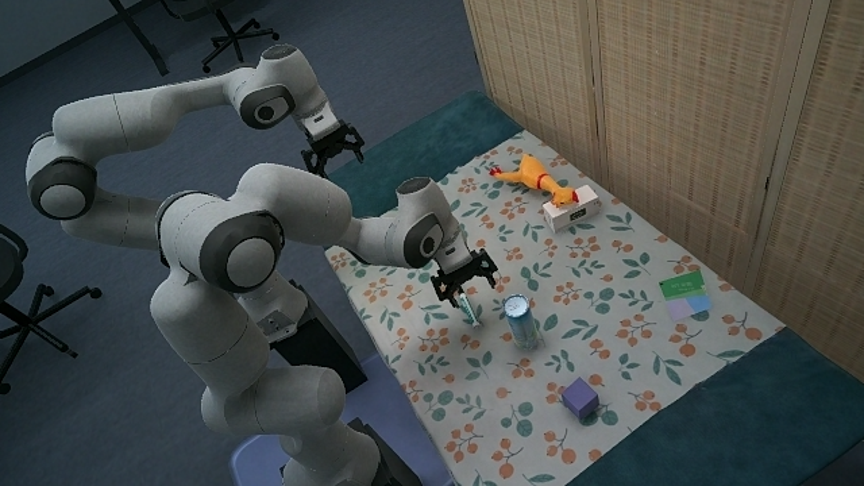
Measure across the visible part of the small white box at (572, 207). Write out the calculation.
Real size ~ 13.8 cm
Edge pixels: (547, 220), (597, 196)
Apparent size = sqrt((597 - 547)**2 + (220 - 196)**2) = 55 px
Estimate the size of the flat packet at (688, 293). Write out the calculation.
Real size ~ 9.1 cm
Edge pixels: (665, 301), (705, 288)
Apparent size = sqrt((705 - 665)**2 + (301 - 288)**2) = 42 px
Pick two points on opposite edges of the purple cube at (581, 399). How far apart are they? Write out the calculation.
Real size ~ 6.8 cm
Edge pixels: (568, 386), (592, 410)
Apparent size = sqrt((592 - 568)**2 + (410 - 386)**2) = 34 px
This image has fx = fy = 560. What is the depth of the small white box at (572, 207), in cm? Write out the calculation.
Depth = focal length * real size / apparent size = 560 * 13.8 / 55 = 140.5 cm
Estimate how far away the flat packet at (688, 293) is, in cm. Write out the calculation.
Depth = focal length * real size / apparent size = 560 * 9.1 / 42 = 121.3 cm
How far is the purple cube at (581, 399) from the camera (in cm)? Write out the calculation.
Depth = focal length * real size / apparent size = 560 * 6.8 / 34 = 112.0 cm
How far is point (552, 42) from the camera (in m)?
1.516
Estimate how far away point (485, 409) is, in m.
1.210
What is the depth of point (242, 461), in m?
1.742
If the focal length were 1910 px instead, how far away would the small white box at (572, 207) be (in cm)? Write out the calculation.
Depth = focal length * real size / apparent size = 1910 * 13.8 / 55 = 479.2 cm
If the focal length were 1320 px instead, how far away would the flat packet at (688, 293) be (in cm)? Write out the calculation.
Depth = focal length * real size / apparent size = 1320 * 9.1 / 42 = 286.0 cm
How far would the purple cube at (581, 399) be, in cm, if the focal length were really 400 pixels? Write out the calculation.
Depth = focal length * real size / apparent size = 400 * 6.8 / 34 = 80.0 cm
